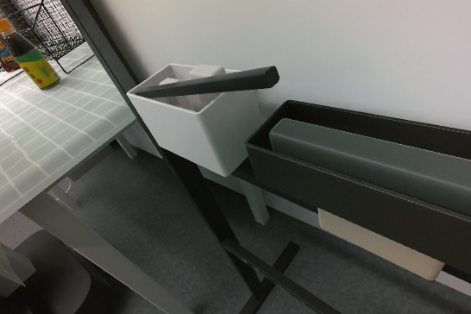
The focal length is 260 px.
Q: The small dark seasoning bottle at pixel <30, 60> — how wide is it in reality?
A: 5.6 centimetres
Q: what is distance of the small dark seasoning bottle at pixel <30, 60> to the camera
A: 59.7 centimetres
Q: Quick one: depth of the black wire rack at pixel <66, 52>?
A: 69.3 centimetres
